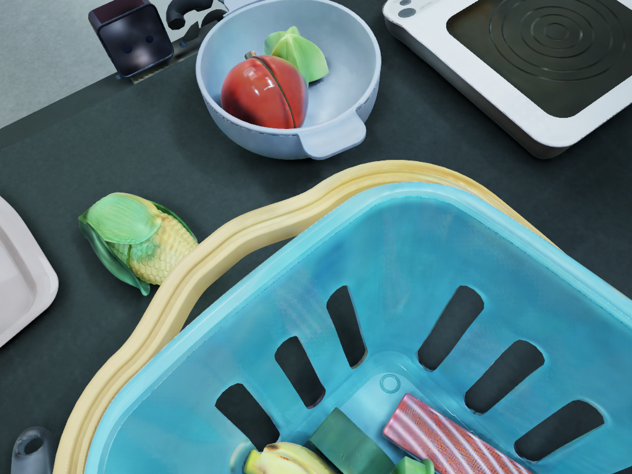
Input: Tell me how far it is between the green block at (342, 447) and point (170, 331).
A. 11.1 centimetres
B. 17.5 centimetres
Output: A
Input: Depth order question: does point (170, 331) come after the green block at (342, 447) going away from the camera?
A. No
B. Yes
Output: A
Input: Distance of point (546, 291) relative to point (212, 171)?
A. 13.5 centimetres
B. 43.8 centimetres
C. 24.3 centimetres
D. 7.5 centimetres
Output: C
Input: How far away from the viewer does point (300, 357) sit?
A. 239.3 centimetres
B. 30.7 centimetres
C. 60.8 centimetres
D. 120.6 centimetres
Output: B
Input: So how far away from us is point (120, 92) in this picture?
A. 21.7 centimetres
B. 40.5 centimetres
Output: B
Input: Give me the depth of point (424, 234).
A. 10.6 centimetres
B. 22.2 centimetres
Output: B
